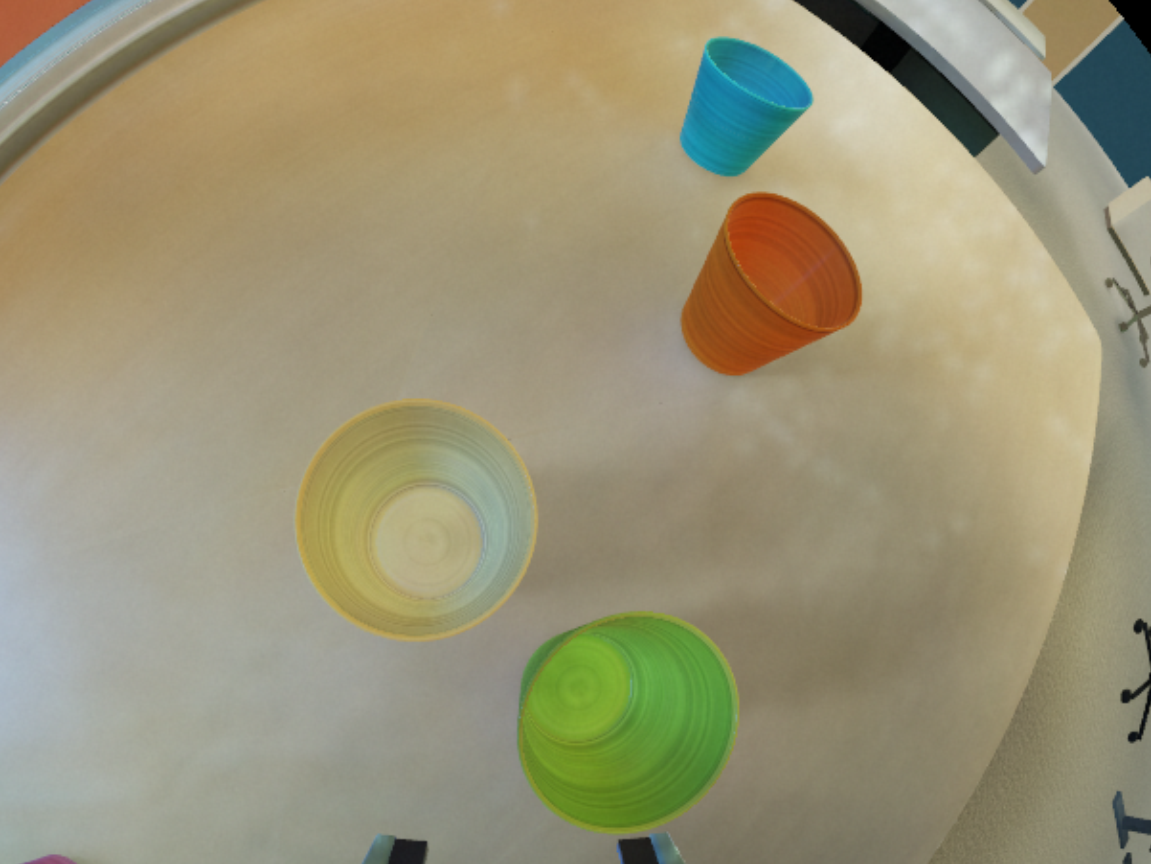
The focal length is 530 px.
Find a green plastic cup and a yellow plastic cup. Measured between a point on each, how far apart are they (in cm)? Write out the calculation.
Green plastic cup: pixel (652, 753), depth ≈ 19.5 cm
Yellow plastic cup: pixel (416, 545), depth ≈ 24.1 cm
Offset across the image ≈ 13.0 cm
Depth offset = 24.1 - 19.5 = 4.6 cm
Straight-line distance = √(offset across the image² + depth offset²) = √(13.0² + 4.6²) = 13.8 cm
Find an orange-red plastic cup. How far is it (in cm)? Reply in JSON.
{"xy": [761, 286], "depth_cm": 26.6}
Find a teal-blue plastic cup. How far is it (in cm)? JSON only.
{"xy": [738, 121], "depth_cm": 25.2}
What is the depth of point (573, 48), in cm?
32.5
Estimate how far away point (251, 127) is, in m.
0.279
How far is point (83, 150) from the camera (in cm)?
26.4
